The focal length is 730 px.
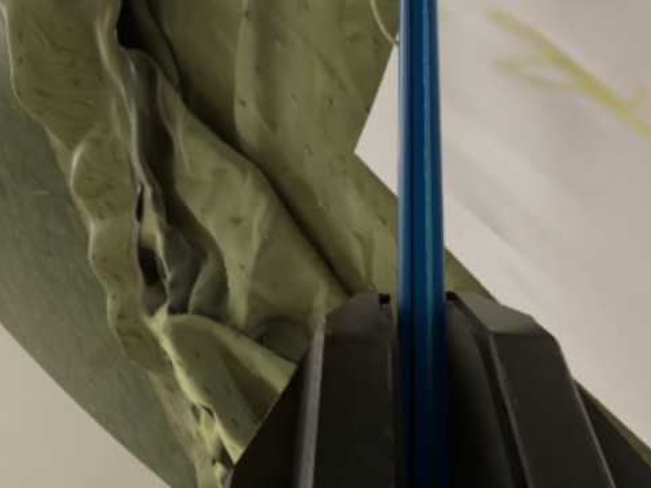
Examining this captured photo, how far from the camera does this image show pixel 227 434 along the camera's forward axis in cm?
30.3

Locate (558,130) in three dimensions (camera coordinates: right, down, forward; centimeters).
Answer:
(5.0, -2.5, 15.5)

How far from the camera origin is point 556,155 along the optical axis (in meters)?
0.158

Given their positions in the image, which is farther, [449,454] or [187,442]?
[187,442]

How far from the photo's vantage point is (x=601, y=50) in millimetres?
139

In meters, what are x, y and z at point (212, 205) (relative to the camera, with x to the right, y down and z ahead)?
(-0.041, -0.014, 0.264)

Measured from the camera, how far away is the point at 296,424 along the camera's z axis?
0.074 metres

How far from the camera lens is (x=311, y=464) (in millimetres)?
61

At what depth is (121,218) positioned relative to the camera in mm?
357

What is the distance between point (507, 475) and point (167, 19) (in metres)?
0.222

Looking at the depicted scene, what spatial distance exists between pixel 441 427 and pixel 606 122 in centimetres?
8.3

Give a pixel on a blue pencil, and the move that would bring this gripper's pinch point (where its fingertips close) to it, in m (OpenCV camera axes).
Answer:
[419, 205], offset (0.000, -0.015, -0.001)

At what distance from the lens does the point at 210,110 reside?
256 millimetres

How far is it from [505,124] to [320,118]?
2.68 inches

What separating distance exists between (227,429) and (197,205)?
96 mm

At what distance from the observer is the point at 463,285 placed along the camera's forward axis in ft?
0.672

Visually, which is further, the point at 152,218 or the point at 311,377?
the point at 152,218

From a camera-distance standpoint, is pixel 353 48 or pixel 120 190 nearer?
pixel 353 48
